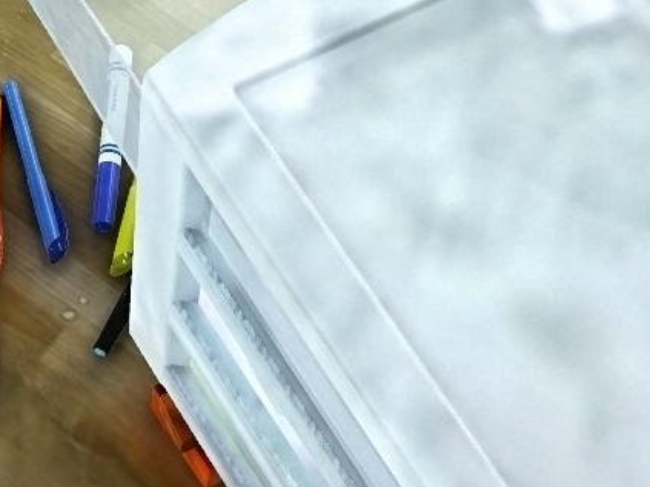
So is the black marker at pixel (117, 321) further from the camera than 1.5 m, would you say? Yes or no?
No
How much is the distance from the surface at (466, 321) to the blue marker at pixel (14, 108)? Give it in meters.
0.463 m
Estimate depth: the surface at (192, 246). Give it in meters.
0.705 m
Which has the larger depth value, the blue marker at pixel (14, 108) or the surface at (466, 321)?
The blue marker at pixel (14, 108)
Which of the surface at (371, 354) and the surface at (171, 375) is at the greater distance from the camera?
The surface at (171, 375)
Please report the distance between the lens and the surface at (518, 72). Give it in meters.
0.692 m
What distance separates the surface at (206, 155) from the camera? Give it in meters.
0.643 m
